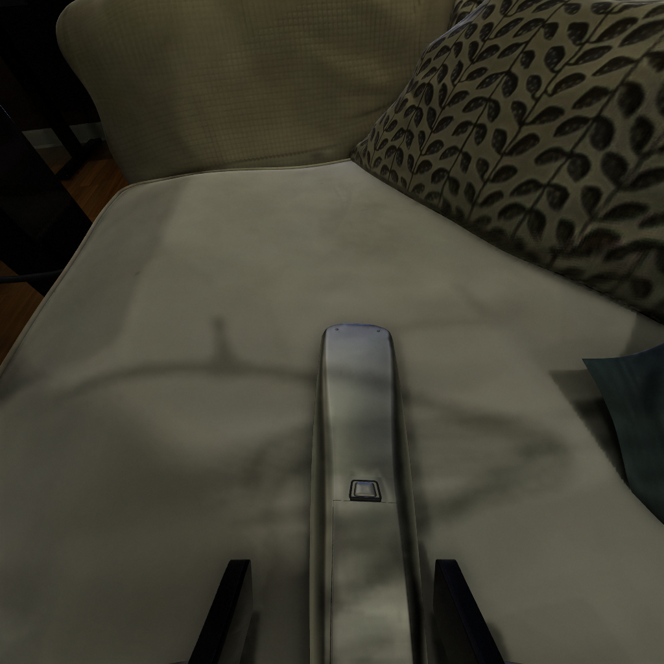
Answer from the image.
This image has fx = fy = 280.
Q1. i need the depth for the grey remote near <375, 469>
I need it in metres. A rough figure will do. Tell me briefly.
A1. Estimated at 0.12 m.

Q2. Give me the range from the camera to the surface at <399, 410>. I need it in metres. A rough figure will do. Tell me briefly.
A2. About 0.14 m from the camera.

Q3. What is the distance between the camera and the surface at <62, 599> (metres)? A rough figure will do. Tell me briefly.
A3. Around 0.11 m.

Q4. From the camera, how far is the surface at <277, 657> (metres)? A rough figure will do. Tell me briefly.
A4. 0.10 m.

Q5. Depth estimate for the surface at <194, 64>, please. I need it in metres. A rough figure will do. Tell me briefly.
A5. Somewhere near 0.36 m.

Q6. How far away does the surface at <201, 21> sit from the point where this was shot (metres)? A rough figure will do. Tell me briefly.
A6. About 0.35 m.

